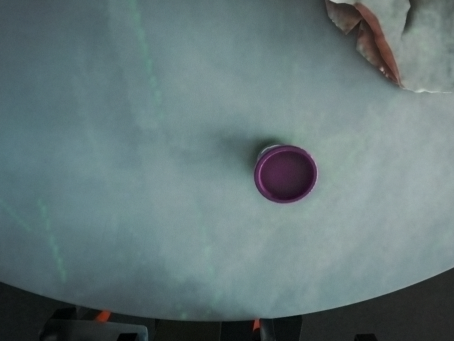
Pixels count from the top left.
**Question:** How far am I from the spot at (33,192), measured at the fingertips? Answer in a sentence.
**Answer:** The spot at (33,192) lies roughly 10.7 inches from the fingertips.

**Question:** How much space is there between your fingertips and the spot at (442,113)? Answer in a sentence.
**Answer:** The distance separating the spot at (442,113) from the fingertips is 10.7 inches.

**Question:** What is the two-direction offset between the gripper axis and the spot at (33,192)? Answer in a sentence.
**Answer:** The sideways and vertical offset from the gripper's axis to the spot at (33,192) is 8.1 inches left and 0.5 inches up.

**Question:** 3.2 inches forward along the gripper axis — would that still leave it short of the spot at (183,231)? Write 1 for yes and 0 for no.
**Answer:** 1

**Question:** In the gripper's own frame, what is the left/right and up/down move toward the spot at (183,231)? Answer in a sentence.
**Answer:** In gripper coordinates, pointing the fingers straight at the spot at (183,231) calls for a shift of 2.6 inches left and 1.2 inches down.

